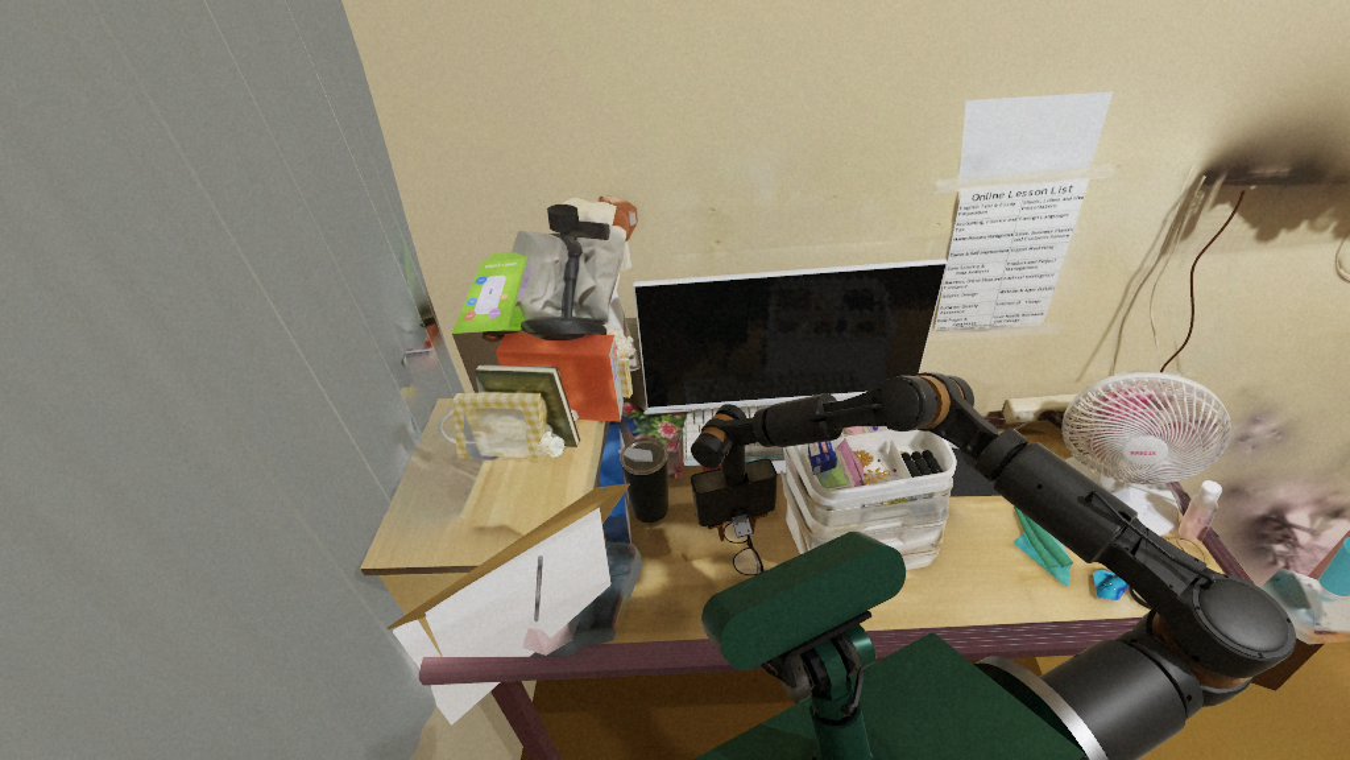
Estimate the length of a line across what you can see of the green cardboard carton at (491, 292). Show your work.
Physical span ≈ 14.0 cm
Opposite edges: (481, 330), (502, 252)
Apparent span = √((502 - 481)² + (330 - 252)²) = 81 px
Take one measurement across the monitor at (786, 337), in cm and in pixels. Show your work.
Physical span ≈ 52.7 cm
Opposite edges: (640, 348), (930, 327)
Apparent span = √((930 - 640)² + (348 - 327)²) = 291 px
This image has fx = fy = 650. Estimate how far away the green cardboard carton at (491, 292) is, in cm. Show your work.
Distance = focal length · physical span / apparent span = 650 · 14.0 / 81 = 112.3 cm
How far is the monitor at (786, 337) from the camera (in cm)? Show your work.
Distance = focal length · physical span / apparent span = 650 · 52.7 / 291 = 117.7 cm
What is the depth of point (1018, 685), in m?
0.591
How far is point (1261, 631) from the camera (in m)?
0.581
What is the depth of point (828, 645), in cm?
48.8
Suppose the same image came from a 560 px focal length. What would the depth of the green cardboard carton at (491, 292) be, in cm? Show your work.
Distance = focal length · physical span / apparent span = 560 · 14.0 / 81 = 96.8 cm
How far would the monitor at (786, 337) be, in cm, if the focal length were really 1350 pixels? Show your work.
Distance = focal length · physical span / apparent span = 1350 · 52.7 / 291 = 244.5 cm
